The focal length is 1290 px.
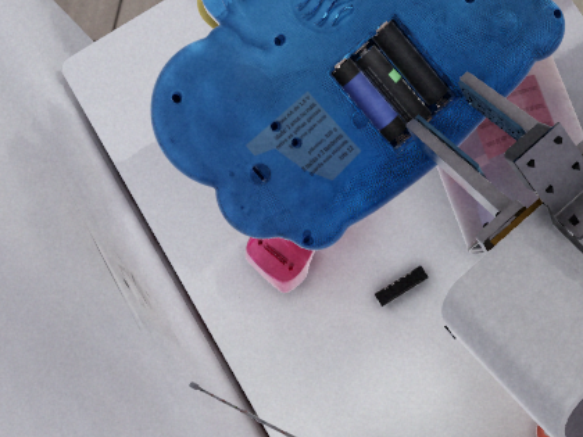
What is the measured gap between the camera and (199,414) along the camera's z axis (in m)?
0.941

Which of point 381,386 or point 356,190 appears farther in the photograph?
point 381,386

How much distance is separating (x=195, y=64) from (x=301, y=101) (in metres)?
0.060

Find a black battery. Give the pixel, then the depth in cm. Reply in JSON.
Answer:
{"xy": [400, 58], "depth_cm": 69.1}

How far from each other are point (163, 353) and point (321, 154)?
0.309 metres

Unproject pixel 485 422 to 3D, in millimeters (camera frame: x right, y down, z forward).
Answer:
(169, 179, 1124)

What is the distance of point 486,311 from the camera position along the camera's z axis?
1.863ft

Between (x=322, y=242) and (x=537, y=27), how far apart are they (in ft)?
0.548

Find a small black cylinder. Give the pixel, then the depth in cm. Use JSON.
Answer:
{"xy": [411, 283], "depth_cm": 113.9}

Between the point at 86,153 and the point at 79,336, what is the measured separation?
421mm

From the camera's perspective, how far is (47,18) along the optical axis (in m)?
1.413

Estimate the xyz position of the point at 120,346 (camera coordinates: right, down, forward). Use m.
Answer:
(-0.109, 0.081, 0.823)

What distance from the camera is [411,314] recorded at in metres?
1.148

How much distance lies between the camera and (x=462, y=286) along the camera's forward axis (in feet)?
1.906

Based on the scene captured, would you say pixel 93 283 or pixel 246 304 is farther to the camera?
pixel 246 304

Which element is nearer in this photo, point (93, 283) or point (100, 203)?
point (93, 283)

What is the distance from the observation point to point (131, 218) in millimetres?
1164

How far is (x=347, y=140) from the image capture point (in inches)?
27.12

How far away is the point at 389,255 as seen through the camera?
1159 mm
